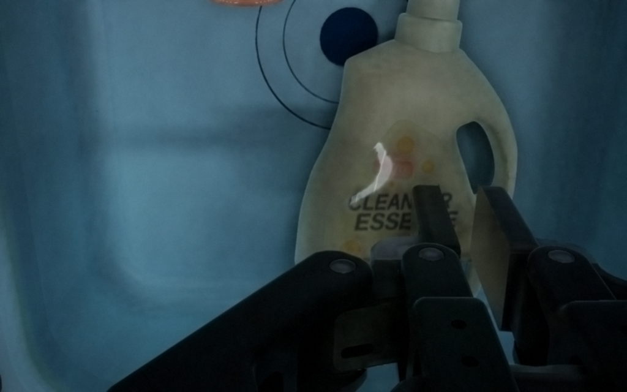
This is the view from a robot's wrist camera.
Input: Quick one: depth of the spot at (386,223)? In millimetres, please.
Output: Estimated at 180 millimetres.
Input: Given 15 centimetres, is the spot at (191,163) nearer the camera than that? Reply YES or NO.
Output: NO
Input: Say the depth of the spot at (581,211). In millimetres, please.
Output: Somewhere near 203 millimetres.
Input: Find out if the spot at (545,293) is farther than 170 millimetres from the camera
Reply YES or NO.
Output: NO
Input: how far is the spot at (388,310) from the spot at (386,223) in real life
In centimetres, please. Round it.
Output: That's roughly 6 centimetres.
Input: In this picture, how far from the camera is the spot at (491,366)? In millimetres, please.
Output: Close to 85 millimetres.
